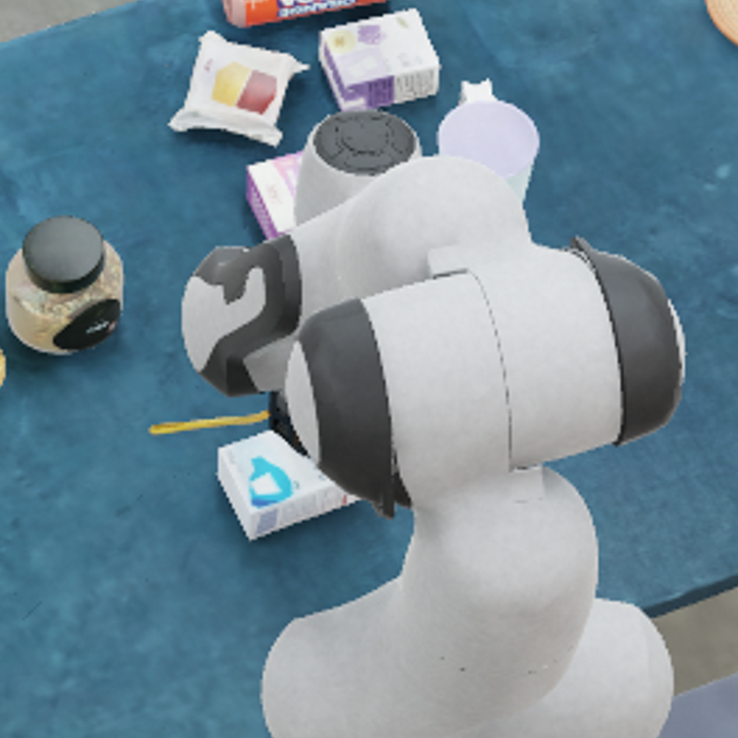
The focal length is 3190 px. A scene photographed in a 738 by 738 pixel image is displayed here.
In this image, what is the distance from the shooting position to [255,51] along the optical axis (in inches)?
106.08

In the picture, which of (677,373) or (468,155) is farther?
(468,155)

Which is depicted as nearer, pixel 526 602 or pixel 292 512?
pixel 526 602

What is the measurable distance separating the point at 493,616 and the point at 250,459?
0.721 metres

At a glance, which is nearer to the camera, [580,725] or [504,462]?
[504,462]

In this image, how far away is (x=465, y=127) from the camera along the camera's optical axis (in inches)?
102.31

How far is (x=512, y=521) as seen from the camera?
1745 mm

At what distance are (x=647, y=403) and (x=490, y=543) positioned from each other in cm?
11.4

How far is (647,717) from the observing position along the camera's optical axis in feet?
6.533

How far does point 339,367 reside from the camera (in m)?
1.708

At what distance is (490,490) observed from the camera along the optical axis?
68.82 inches

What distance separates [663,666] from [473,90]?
0.722 m

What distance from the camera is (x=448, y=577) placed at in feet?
5.759

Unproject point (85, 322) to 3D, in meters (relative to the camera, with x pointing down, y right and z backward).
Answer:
(-0.036, -0.222, -2.499)

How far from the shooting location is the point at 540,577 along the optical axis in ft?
5.721

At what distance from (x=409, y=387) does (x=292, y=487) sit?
746 mm

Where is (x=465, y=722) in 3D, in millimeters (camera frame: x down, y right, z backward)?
(208, 57, -1905)
